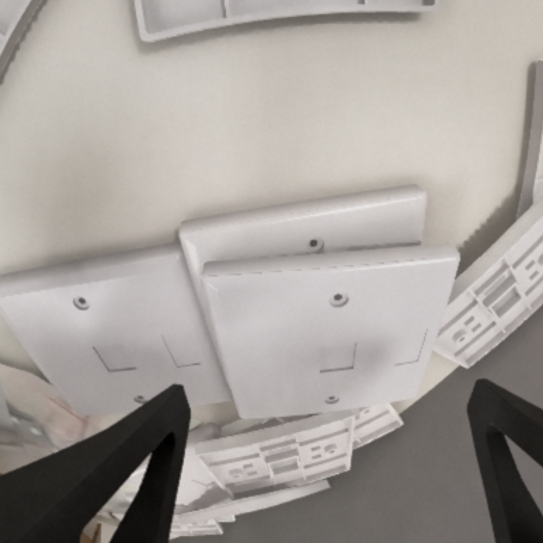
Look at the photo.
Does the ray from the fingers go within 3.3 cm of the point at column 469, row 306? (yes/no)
No.
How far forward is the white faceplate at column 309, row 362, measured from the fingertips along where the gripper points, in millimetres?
It's 32 mm.
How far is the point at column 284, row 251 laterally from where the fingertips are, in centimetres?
From here, 1.6 cm to the left.
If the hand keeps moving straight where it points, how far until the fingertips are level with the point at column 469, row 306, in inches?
About 2.4 in, forward only.
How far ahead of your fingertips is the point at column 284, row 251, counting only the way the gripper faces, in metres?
Roughly 0.036 m ahead of the tips.
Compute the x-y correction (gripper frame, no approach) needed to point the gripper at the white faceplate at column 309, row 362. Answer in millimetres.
You'd move 7 mm to the left and 11 mm down.
